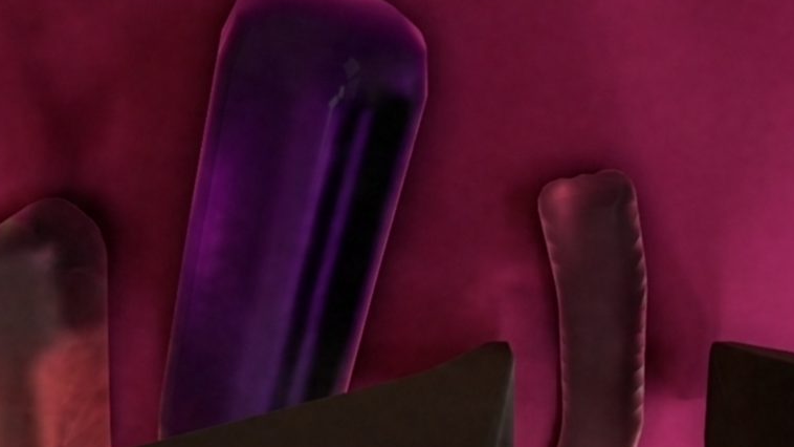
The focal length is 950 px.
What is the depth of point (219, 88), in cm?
8.4
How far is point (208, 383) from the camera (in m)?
0.096
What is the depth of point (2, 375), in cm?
10.6
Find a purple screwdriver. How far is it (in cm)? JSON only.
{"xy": [300, 161], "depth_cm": 8.3}
